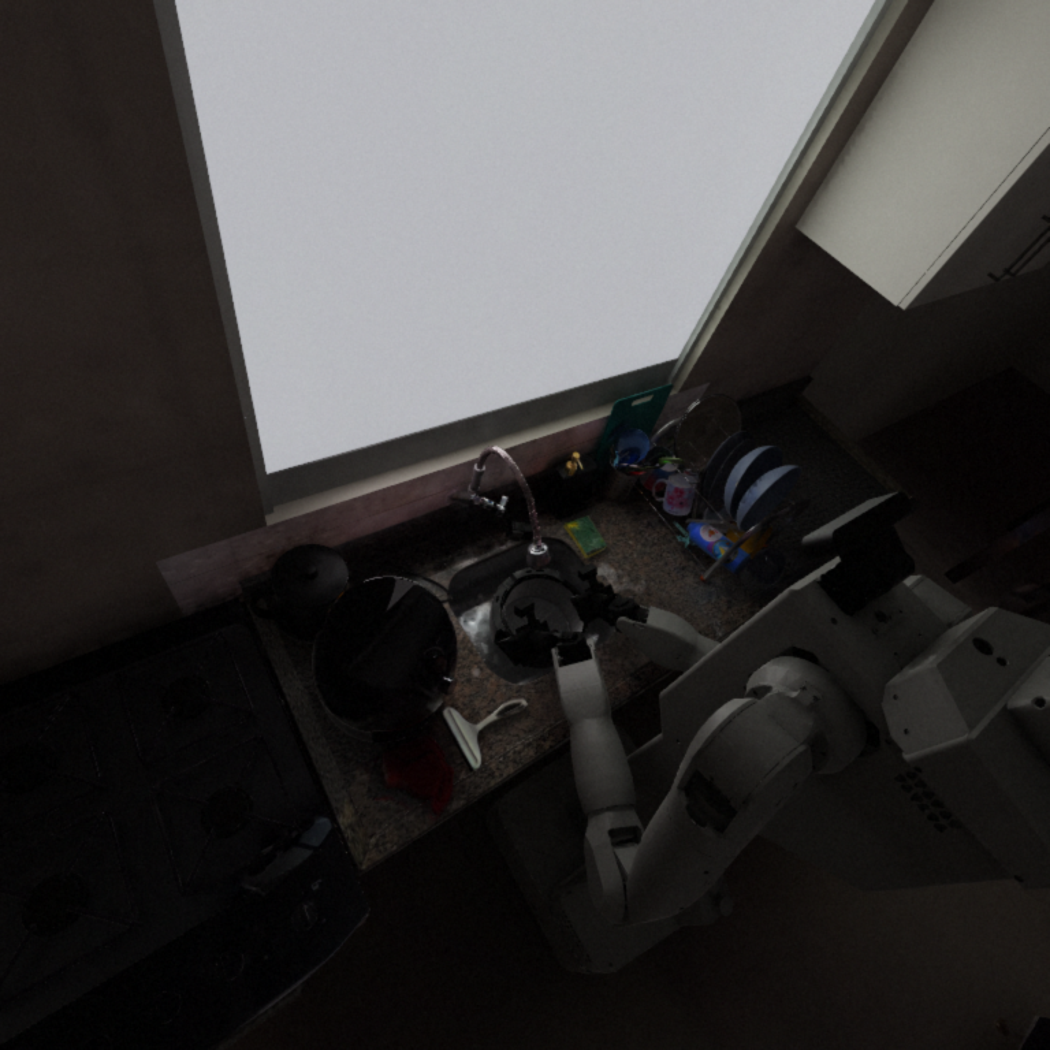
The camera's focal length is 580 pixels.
**Question:** Would you mind estimating how wide the large black round container at (362, 663) is?
**Answer:** about 0.252 m

**Question:** Find the distance between the large black round container at (362, 663) and the black soap dispenser caddy at (562, 495).
**Answer:** about 0.775 m

